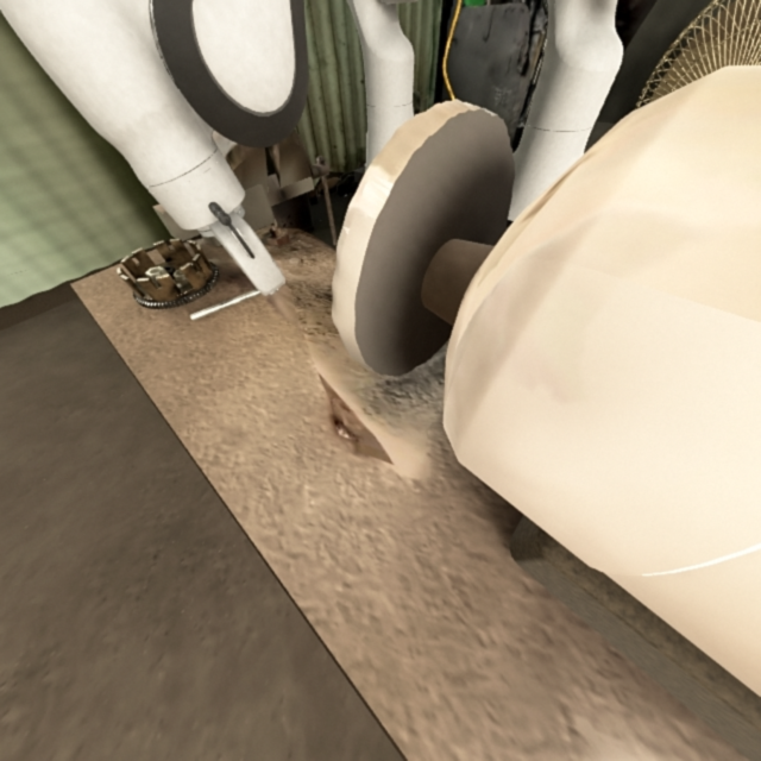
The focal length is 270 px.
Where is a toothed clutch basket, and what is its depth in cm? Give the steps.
Location: (182, 294)
Opposite edges: (133, 297), (203, 250)
Size in the image = √((203 - 133)² + (297 - 250)²) = 84 px
Real size ≈ 11.5 cm
Depth = focal length × real size / size in the image = 270 × 11.5 / 84 = 37.0 cm
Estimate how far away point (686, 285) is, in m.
0.065
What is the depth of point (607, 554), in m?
0.097
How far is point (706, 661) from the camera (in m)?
0.135
